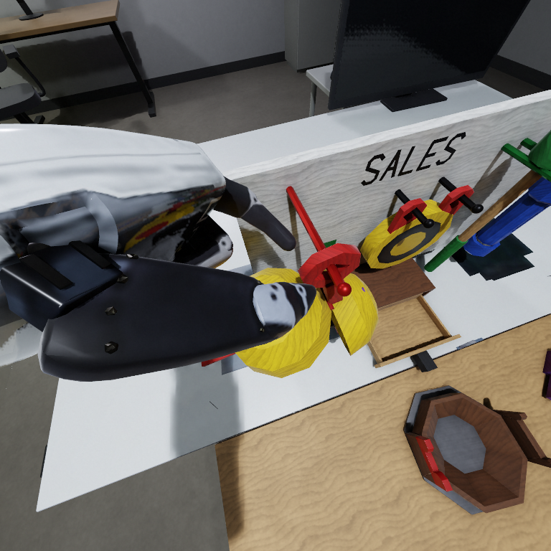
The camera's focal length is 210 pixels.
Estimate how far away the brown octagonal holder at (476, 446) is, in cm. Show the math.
Physical size: about 11.8 cm
Opposite edges: (456, 503), (490, 409)
Size in pixels = sqrt((490 - 456)^2 + (503 - 409)^2) = 100 px
Distance = focal length * physical size / size in pixels = 210 * 11.8 / 100 = 24.8 cm
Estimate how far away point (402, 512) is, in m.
0.247
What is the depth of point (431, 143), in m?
0.183
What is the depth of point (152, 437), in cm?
29.7
